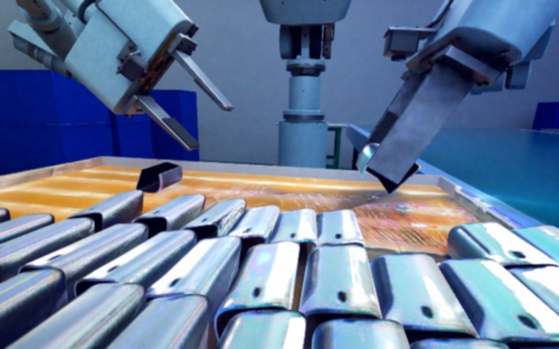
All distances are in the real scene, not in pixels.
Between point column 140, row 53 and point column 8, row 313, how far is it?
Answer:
~29.3 cm
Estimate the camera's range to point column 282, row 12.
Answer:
~70.3 cm
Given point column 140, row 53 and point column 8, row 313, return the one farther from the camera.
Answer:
Point column 140, row 53
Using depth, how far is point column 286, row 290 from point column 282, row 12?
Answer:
~74.1 cm
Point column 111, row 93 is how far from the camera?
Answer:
~34.1 cm
